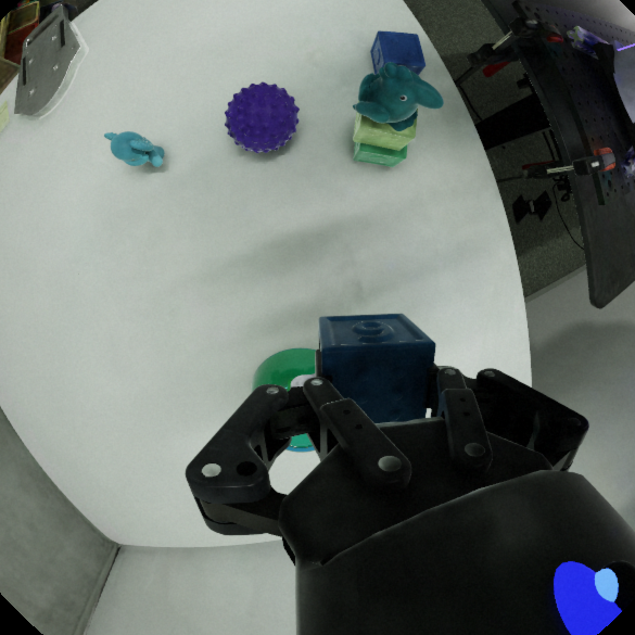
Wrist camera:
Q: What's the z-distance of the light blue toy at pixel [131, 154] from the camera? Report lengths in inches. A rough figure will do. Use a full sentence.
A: Along the camera's viewing axis, the light blue toy at pixel [131, 154] is 10 inches out.
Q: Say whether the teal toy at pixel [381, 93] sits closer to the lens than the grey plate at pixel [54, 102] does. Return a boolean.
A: true
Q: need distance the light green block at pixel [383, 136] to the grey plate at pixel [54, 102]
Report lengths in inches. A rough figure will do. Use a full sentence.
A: The grey plate at pixel [54, 102] lies at a distance from the light green block at pixel [383, 136] of about 22 inches.
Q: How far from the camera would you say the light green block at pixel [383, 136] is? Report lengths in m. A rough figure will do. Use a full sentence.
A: The distance between the lens and the light green block at pixel [383, 136] is 0.25 metres.
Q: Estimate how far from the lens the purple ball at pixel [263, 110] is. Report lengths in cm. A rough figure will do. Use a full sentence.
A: Along the camera's viewing axis, the purple ball at pixel [263, 110] is 24 centimetres out.
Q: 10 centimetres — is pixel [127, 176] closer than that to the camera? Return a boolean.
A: false
